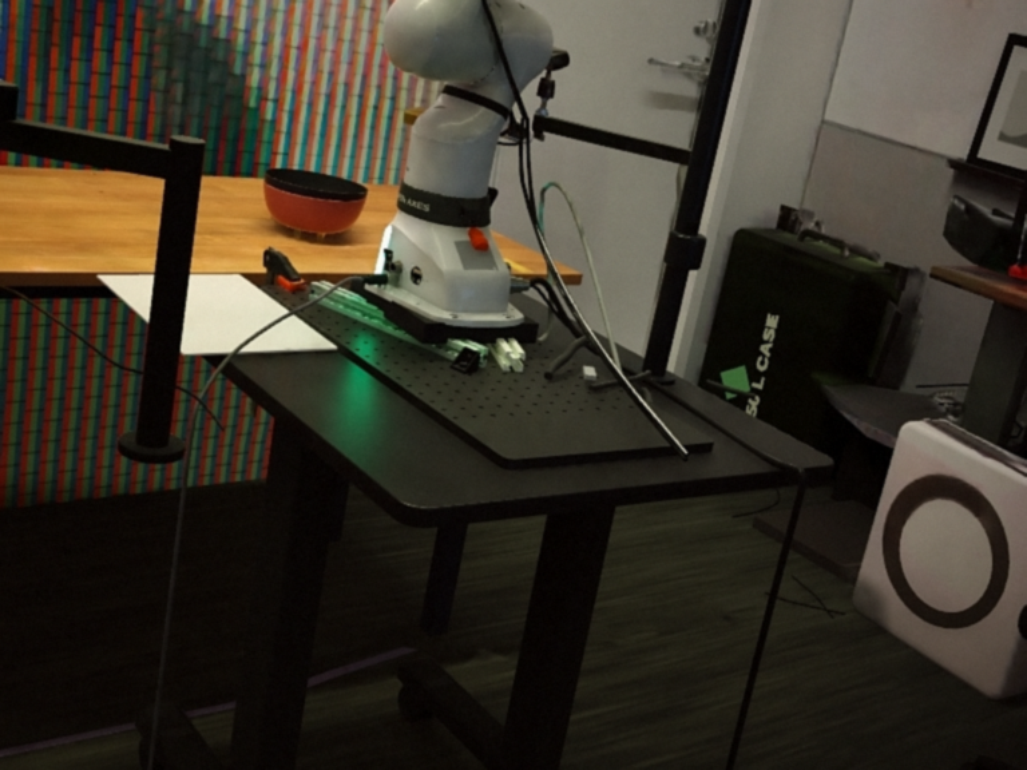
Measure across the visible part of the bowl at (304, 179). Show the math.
Physical span ≈ 16.5 cm
Edges: (265, 176), (367, 194)
Span in pixels = √((367 − 265)² + (194 − 176)²) = 104 px
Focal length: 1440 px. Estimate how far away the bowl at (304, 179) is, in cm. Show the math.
Distance = focal length × physical span ÷ span in pixels = 1440 × 16.5 ÷ 104 = 228.5 cm
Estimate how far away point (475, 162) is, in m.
1.825
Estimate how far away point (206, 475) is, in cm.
312.9
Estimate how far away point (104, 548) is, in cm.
277.1
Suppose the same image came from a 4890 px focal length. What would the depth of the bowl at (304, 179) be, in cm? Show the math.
Distance = focal length × physical span ÷ span in pixels = 4890 × 16.5 ÷ 104 = 775.8 cm
